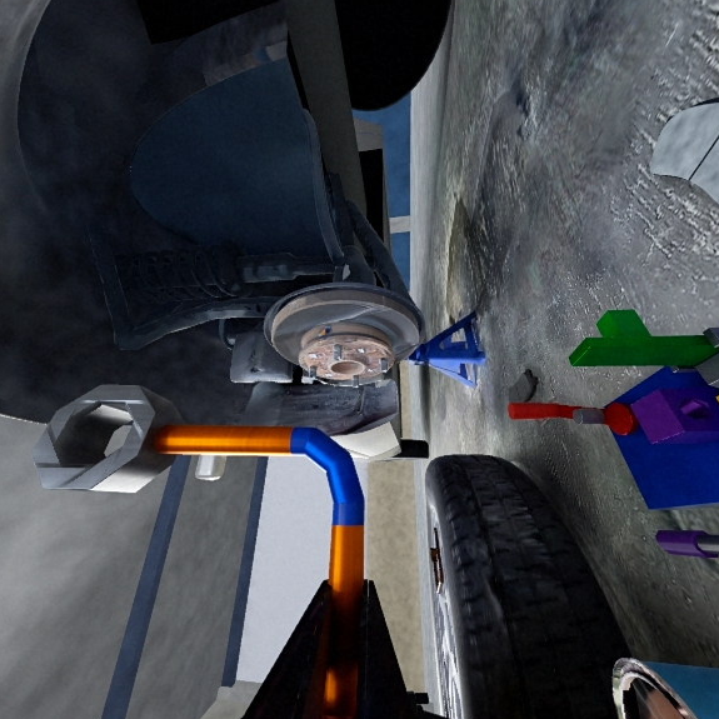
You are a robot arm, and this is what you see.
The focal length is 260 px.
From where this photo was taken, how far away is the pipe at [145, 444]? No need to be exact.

approx. 7 cm

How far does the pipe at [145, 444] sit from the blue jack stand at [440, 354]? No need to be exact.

approx. 80 cm

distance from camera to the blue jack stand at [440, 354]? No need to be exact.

approx. 80 cm

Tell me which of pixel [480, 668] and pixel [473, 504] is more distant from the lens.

pixel [473, 504]

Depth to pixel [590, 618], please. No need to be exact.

approx. 25 cm

